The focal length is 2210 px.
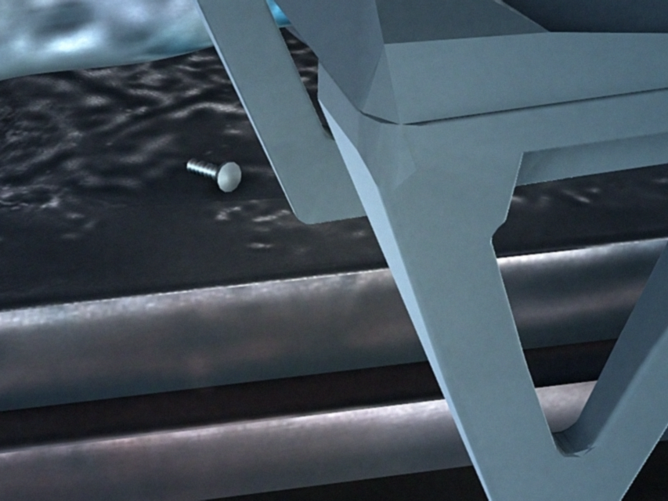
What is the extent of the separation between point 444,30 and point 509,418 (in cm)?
6.3

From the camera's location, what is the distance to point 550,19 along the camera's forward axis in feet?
0.798

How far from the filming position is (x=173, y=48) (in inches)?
19.09

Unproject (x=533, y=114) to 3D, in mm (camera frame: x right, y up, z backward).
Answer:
(21, 14, -235)

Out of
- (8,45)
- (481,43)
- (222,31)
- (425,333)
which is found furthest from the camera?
(8,45)

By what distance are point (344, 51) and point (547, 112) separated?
23mm

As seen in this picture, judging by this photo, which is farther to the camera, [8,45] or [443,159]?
[8,45]

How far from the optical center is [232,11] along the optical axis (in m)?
0.346

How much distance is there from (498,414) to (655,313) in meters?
0.023

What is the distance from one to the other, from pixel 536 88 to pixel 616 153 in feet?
0.074

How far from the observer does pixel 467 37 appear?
0.230 m

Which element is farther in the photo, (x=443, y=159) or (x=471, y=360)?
(x=471, y=360)

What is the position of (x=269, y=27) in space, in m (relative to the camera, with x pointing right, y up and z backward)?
(-0.010, 0.035, -0.349)

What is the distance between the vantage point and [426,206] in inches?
9.41

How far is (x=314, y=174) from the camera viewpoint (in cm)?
36.3

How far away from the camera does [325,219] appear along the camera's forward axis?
368 millimetres

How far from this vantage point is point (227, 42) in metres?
0.348
